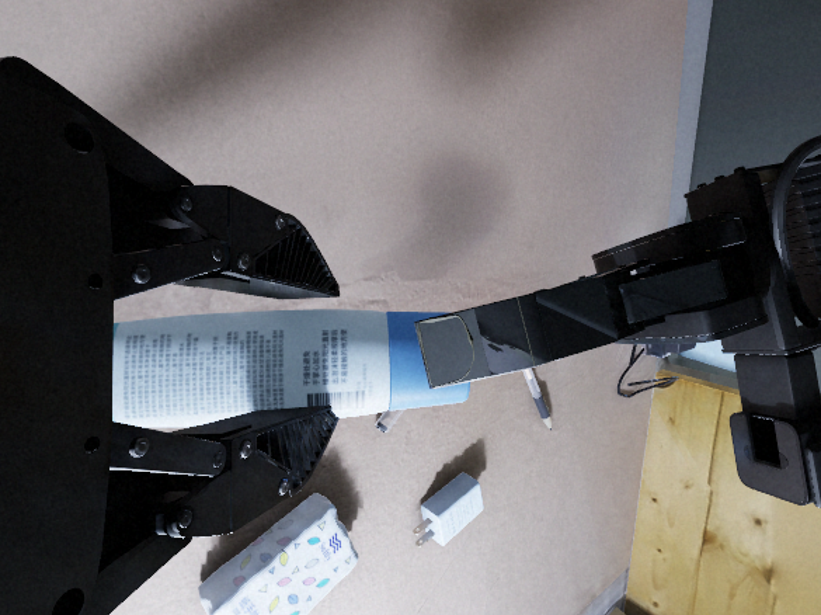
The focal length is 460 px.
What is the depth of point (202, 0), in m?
0.22
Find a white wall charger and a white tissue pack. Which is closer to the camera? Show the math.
White wall charger: pixel (441, 513), depth ≈ 36.6 cm
White tissue pack: pixel (250, 593), depth ≈ 25.8 cm
Comparison: 25.8 < 36.6
Closer to the camera: white tissue pack
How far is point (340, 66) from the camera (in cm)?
27.1
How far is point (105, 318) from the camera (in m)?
0.07
